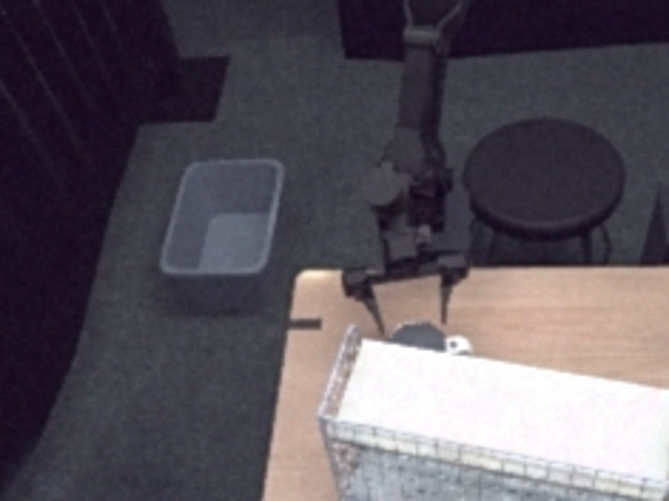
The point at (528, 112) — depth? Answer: 267 centimetres
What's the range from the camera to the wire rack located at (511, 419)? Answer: 102 centimetres
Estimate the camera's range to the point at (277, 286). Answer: 235 centimetres
